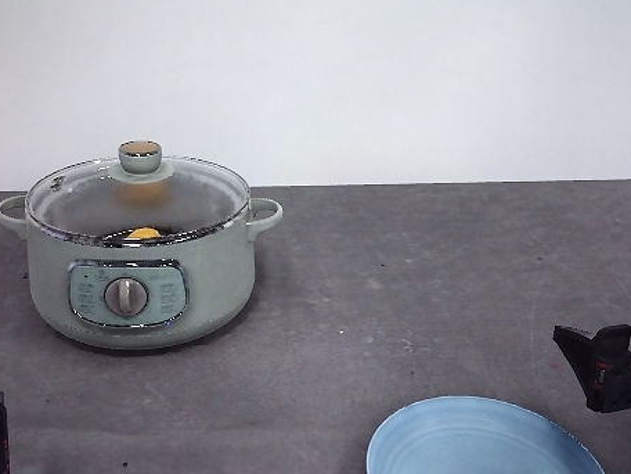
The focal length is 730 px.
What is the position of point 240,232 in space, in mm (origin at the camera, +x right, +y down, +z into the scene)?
(-80, -5, 768)

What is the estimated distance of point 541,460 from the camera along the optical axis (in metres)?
0.640

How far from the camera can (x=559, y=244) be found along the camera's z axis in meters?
1.046

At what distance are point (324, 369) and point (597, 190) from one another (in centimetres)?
71.5

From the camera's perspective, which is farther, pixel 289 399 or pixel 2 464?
pixel 289 399

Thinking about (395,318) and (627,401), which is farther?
(395,318)

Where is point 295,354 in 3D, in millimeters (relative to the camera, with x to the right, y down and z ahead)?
(-21, 125, 776)

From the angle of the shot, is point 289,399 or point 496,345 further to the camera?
point 496,345

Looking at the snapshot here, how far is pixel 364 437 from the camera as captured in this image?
0.664m

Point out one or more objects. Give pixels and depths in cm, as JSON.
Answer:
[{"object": "green steamer", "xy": [179, 287], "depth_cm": 71.6}, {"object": "clear lid", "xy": [121, 190], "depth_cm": 74.4}]

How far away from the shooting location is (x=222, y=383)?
0.726m

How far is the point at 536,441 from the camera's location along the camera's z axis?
655mm

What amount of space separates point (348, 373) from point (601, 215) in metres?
0.603

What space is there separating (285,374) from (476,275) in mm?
333

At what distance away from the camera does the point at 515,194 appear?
1210 millimetres

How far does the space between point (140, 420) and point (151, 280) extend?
131 millimetres

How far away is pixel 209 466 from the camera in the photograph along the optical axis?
0.623 m

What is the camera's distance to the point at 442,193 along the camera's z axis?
1.202 m
